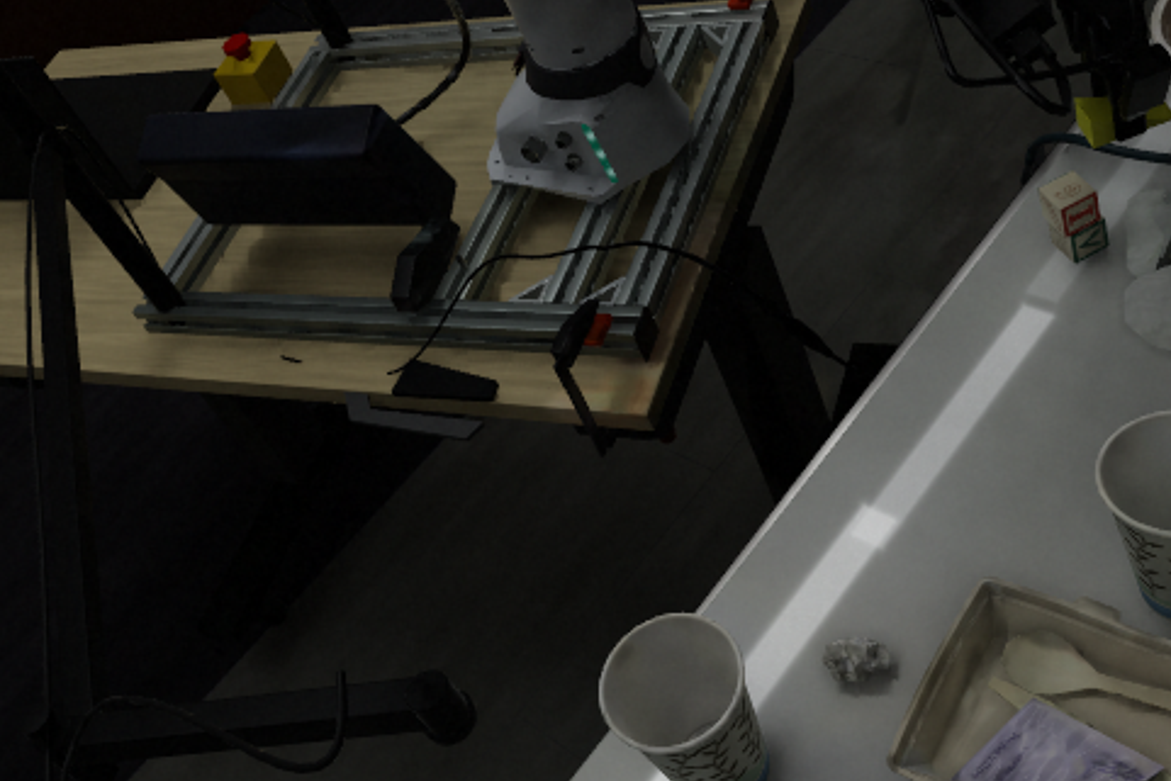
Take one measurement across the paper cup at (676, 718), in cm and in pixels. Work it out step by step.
True span ≈ 8.1 cm
Edges: (615, 735), (749, 700)
Span in the image = √((749 - 615)² + (735 - 700)²) = 138 px
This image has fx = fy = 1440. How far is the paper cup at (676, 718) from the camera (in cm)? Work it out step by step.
Depth = focal length · true span / span in the image = 1440 · 8.1 / 138 = 84.5 cm
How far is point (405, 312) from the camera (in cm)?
143.9
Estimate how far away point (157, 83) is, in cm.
200.1
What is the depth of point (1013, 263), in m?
1.109
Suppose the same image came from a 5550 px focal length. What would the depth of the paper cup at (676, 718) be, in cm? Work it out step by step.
Depth = focal length · true span / span in the image = 5550 · 8.1 / 138 = 325.8 cm
